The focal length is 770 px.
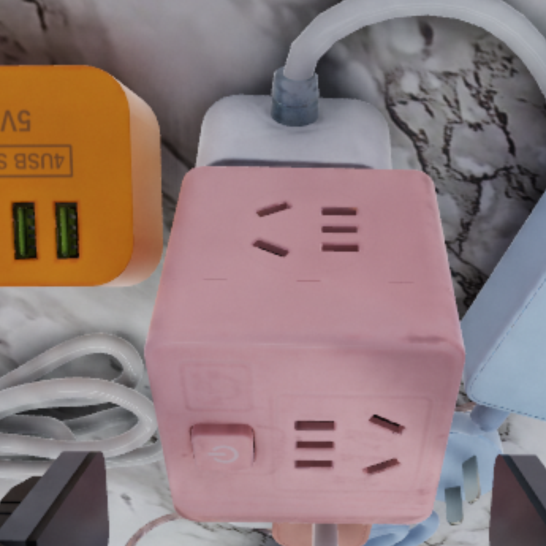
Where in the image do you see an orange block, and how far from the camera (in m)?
[56, 190], 0.180 m

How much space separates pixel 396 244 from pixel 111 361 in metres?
0.146

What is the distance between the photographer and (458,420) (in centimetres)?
25.8

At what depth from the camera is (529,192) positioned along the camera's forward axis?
22.2 cm

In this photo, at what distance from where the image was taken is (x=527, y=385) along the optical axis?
0.218m

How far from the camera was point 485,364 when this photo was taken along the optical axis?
0.701ft

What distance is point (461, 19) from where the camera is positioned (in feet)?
0.610

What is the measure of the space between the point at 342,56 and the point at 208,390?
0.098 meters

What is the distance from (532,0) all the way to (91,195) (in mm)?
114

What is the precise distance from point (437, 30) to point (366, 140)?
32mm

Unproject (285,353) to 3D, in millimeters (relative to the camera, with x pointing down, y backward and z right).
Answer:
(15, -140, 2)

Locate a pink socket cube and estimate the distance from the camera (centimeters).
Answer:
[322, 377], 14.3 centimeters

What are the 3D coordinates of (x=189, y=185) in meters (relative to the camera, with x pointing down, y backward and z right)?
(-0.019, -0.179, -0.019)

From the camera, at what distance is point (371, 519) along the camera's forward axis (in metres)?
0.172

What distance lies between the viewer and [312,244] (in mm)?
160

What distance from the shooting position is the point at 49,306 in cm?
25.9
